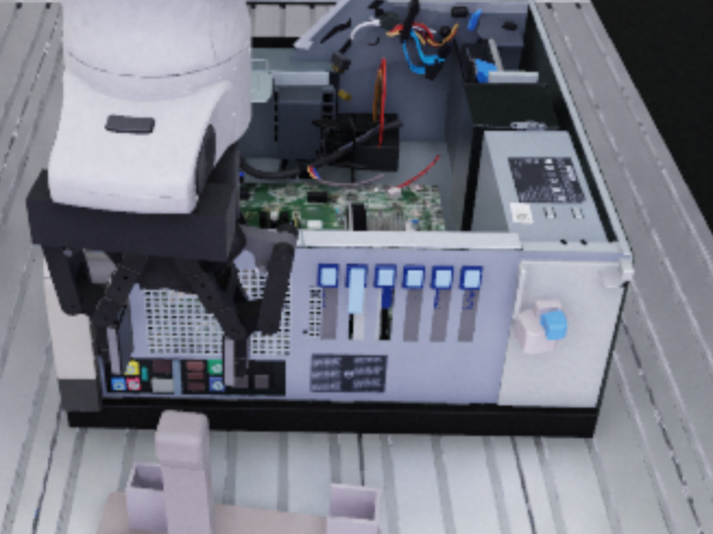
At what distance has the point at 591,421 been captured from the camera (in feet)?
2.92

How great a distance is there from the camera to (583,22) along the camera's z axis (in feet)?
4.92

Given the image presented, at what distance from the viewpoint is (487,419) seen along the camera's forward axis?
0.88 m

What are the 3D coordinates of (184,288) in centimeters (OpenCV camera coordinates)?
(-9.3, 1.2, 59.9)

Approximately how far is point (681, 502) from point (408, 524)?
0.20 metres

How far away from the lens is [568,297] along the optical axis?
2.699 ft

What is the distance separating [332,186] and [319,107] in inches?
3.11

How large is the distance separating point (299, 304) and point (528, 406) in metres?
0.20

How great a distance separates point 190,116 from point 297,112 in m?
0.64

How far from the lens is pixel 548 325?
2.625ft

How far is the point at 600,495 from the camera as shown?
85.6cm

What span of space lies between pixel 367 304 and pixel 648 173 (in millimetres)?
507

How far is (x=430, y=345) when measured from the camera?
33.48 inches

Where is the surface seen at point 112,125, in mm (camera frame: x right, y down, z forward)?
(-106, -61, 478)

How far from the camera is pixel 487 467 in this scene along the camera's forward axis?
0.87 meters

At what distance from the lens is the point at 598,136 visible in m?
1.27

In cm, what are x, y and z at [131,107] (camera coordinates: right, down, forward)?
(-9.9, -7.0, 48.6)

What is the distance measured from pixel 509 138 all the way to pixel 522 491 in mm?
289
